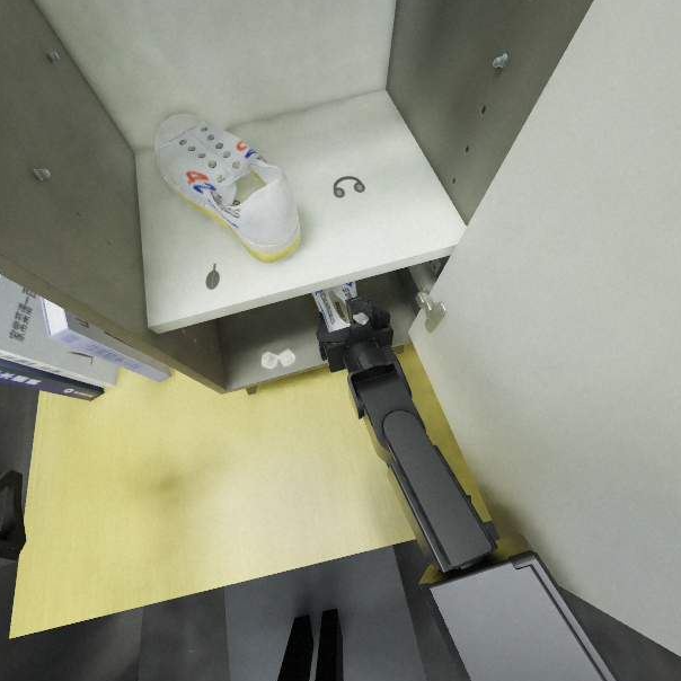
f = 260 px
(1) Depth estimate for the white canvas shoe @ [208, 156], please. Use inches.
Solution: Roughly 12.5 inches from the viewpoint.
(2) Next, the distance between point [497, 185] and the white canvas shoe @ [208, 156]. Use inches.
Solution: Roughly 11.8 inches in a straight line.
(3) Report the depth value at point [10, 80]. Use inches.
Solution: I'd say 8.1 inches.
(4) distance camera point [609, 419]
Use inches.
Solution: I'd estimate 7.4 inches.
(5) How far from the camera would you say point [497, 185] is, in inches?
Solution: Estimated at 9.5 inches.
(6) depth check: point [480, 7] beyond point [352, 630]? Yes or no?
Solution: no
